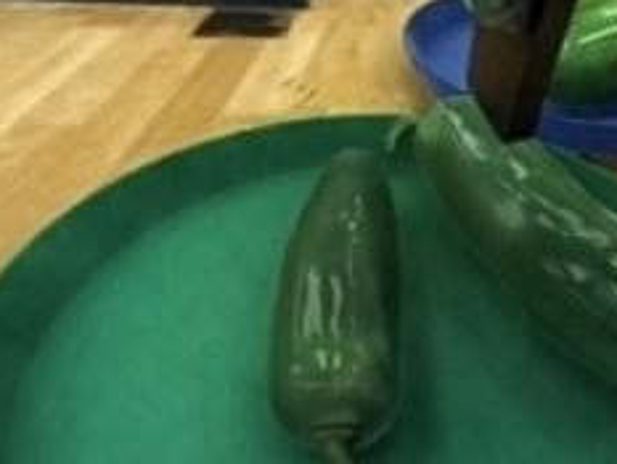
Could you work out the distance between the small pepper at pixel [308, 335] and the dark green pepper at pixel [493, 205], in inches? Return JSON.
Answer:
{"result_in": 2.5}
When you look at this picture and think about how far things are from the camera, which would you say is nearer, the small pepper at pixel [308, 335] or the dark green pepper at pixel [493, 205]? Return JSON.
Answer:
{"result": "small pepper"}
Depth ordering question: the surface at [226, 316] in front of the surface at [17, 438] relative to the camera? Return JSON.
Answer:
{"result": false}
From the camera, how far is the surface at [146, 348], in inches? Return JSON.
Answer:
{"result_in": 6.7}
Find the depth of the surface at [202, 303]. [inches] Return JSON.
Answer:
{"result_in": 7.1}
